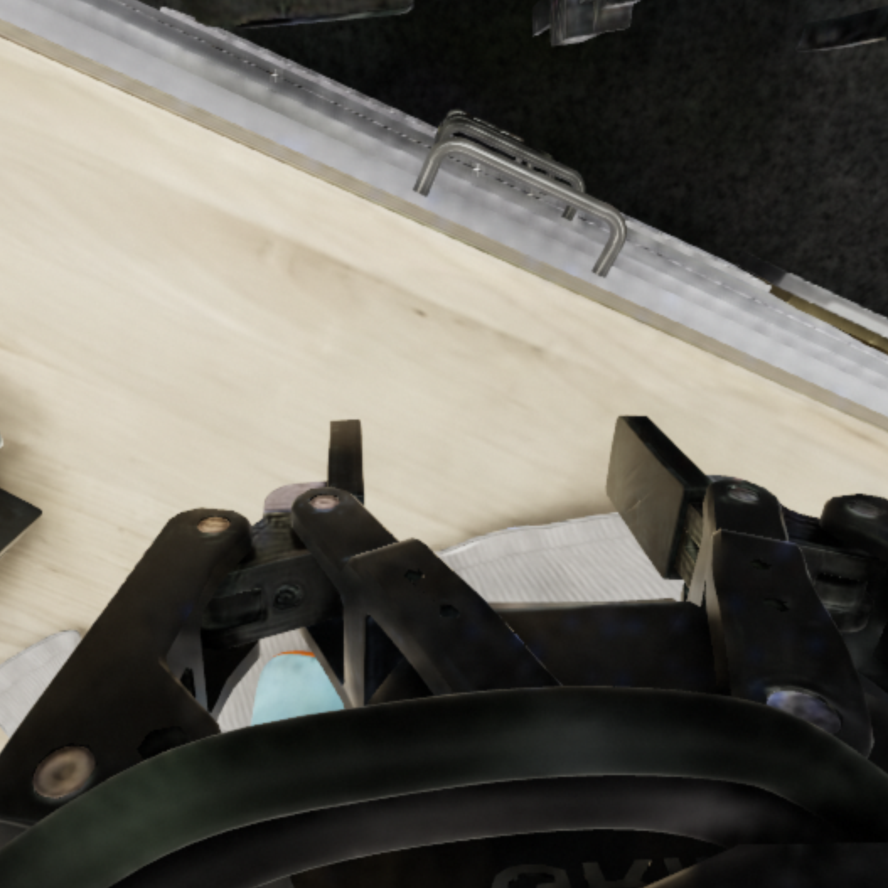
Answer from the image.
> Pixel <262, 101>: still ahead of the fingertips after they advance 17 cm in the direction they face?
yes
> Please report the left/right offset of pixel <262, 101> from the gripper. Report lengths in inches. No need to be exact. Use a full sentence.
The lateral move that lines the hand up with pixel <262, 101> is 3 in to the left.
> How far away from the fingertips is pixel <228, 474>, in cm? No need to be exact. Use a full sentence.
Right now, pixel <228, 474> is 15 cm from the gripper tips.
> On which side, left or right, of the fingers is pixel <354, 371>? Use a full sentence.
Pixel <354, 371> is positioned to the gripper's left.
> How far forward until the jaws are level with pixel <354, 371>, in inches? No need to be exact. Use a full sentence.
Only counting the approach direction, pixel <354, 371> is forward of the fingertip plane by 4 in.
